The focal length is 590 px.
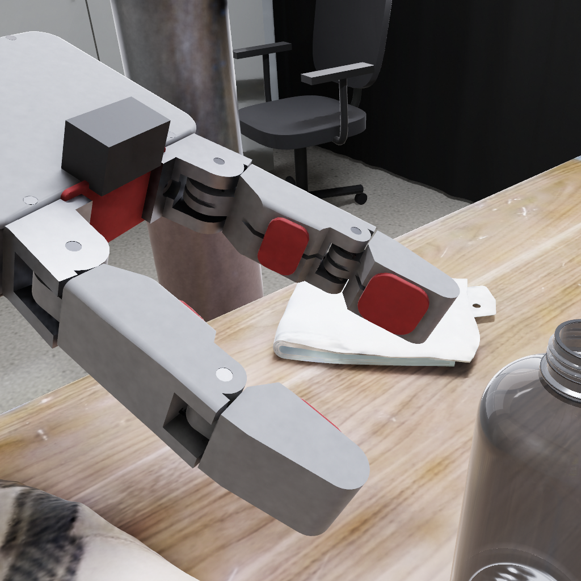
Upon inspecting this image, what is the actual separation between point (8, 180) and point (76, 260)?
0.158 ft

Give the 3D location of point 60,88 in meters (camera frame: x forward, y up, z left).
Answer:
(0.295, 0.100, 0.114)

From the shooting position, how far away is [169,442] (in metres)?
0.22

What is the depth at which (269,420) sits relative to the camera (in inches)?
7.77

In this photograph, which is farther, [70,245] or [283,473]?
[70,245]

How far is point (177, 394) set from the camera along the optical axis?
20.0 centimetres

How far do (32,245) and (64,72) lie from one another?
5.29 inches

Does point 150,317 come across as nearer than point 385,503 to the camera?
Yes

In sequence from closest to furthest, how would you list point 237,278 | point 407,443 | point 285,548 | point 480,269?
point 285,548, point 407,443, point 480,269, point 237,278

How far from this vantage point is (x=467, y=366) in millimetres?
449

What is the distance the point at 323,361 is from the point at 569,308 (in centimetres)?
21.9

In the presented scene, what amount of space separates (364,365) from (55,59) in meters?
0.29

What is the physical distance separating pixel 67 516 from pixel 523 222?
52.7 cm

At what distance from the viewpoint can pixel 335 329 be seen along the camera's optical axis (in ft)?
1.55

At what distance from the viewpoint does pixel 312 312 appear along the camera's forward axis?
1.614ft

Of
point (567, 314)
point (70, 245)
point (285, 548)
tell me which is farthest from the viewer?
point (567, 314)

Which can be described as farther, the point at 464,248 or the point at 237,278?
the point at 237,278

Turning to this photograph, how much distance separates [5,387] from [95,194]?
5.781ft

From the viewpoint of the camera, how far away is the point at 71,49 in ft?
1.07

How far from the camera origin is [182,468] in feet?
1.25

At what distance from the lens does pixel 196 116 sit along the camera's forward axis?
2.354 ft

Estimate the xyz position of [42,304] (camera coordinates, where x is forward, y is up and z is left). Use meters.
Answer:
(0.228, -0.005, 0.095)

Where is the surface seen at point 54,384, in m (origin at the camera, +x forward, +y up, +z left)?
(1.799, -0.286, 0.713)
